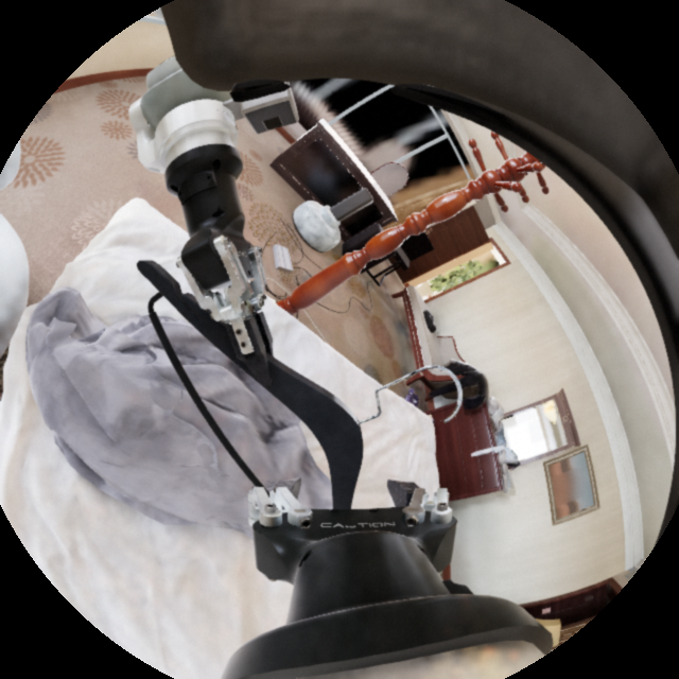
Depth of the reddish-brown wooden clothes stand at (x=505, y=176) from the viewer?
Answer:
54.5 cm
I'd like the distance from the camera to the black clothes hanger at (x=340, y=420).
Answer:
21.5 cm
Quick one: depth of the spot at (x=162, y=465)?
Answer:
27.8 cm
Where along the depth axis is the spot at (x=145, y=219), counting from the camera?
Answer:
45.1 cm
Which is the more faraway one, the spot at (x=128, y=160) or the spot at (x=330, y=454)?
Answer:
the spot at (x=128, y=160)
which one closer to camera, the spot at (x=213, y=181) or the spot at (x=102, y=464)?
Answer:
the spot at (x=213, y=181)
